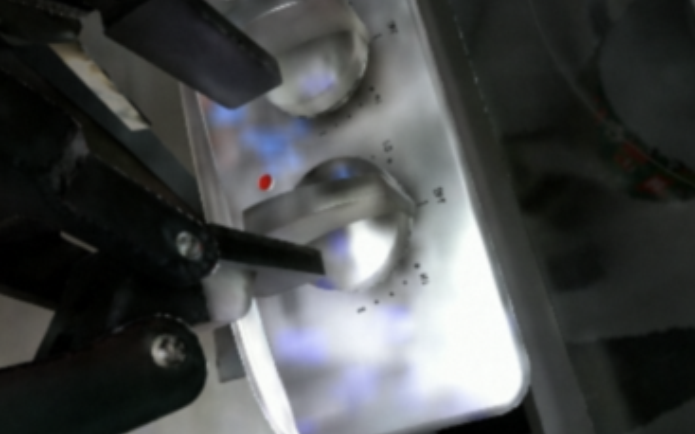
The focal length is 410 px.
farther from camera: the point at (235,397) or the point at (442,107)?
a. the point at (235,397) b. the point at (442,107)
a.
The point at (686,38) is how far from the camera?
a. 170 mm b. 341 mm c. 1372 mm d. 684 mm
a.
How far is it from the point at (368,378) over to the point at (271,258)?
a. 75 mm b. 108 mm
a.
Would you say the point at (271,258) or the point at (305,370) is farther from the camera?
a. the point at (271,258) b. the point at (305,370)
b.
Find the depth of the point at (639,4).
a. 179 mm b. 97 mm c. 333 mm d. 52 mm
a.
